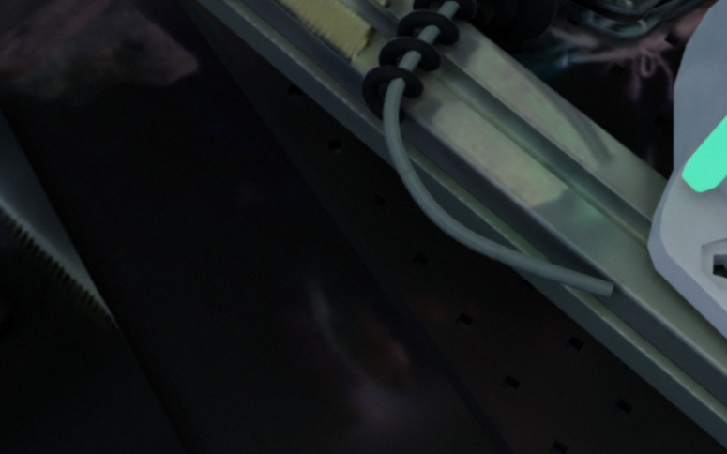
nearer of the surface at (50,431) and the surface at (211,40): The surface at (50,431)
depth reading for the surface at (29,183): 474 mm
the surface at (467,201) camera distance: 456 mm
